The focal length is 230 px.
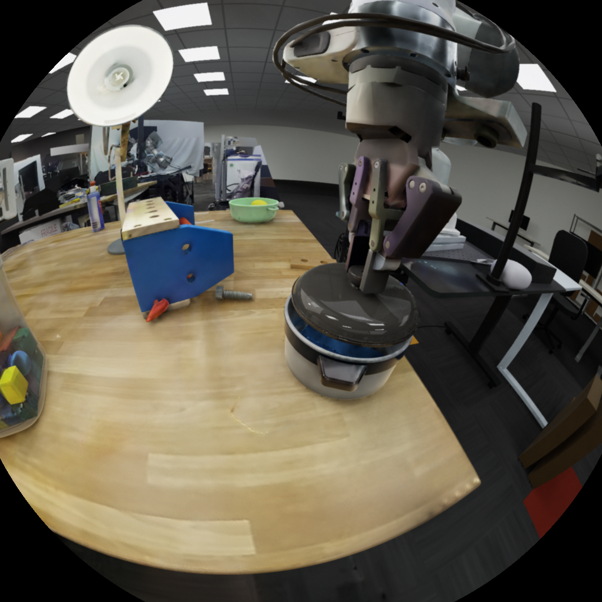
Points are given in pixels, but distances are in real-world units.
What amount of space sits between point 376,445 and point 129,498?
0.202 m

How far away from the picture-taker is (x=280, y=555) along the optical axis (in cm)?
8.5

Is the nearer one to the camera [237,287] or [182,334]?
[182,334]

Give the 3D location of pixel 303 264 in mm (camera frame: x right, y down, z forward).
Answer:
(4, -64, 412)

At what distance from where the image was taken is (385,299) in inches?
7.58

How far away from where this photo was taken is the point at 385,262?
0.159 meters

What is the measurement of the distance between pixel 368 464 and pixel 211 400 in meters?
0.144

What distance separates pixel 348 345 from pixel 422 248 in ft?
0.438

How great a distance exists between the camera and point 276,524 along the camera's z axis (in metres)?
0.105

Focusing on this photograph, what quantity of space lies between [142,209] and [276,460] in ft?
1.213

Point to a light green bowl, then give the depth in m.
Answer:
(251, 214), 0.622 m

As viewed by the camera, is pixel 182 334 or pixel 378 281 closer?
pixel 378 281

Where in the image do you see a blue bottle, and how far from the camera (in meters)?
(91, 198), 0.504 meters

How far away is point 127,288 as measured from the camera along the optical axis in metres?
0.313

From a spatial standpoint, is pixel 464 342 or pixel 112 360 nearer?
pixel 112 360

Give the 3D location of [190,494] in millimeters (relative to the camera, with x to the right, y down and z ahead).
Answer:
(-78, 138, 112)

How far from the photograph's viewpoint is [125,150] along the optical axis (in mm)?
350

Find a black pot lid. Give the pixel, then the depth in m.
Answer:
(362,322), 0.167 m

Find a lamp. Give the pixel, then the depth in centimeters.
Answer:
[141, 95], 19.9 centimeters

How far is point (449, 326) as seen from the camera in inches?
57.26

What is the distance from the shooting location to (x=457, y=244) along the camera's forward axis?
2.143 feet
